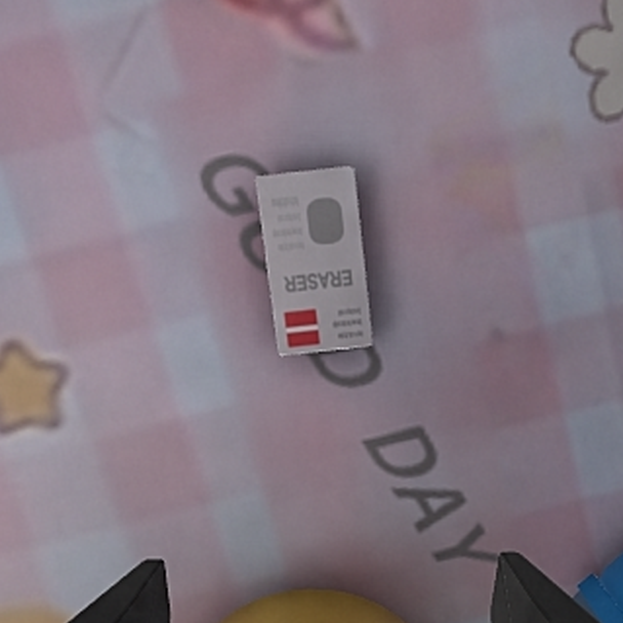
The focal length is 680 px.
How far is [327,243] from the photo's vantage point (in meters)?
0.176

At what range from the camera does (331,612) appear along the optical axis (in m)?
0.184

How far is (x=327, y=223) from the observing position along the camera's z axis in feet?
0.575

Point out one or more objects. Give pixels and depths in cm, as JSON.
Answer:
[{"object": "small white block", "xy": [313, 295], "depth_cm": 17.7}]

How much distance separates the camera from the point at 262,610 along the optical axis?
18.9 centimetres

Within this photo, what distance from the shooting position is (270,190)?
175 millimetres

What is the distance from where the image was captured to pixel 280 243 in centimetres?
17.6

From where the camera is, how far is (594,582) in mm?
186
